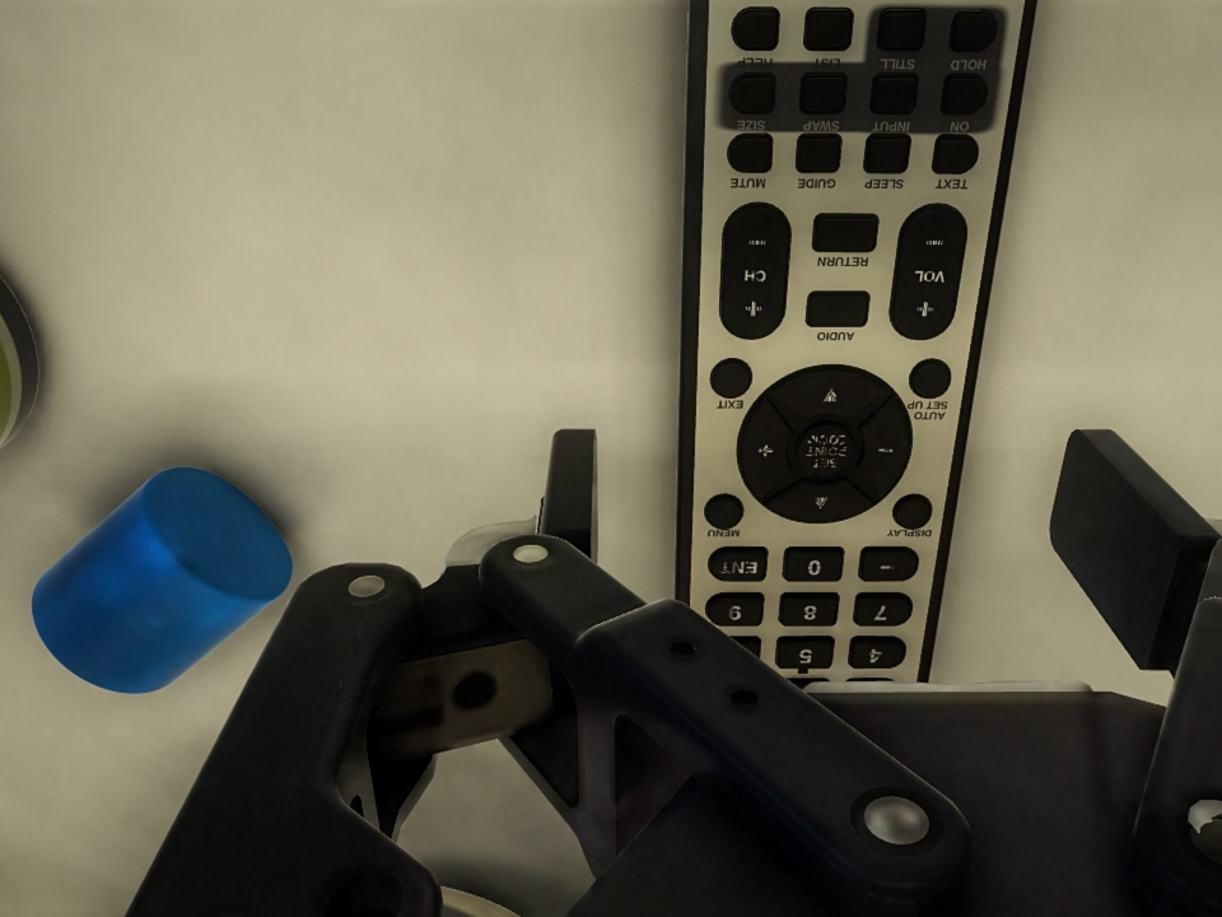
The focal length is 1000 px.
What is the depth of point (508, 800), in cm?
23.5
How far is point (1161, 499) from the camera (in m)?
0.14
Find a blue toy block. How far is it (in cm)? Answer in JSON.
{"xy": [183, 531], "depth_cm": 17.5}
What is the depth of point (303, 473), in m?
0.20
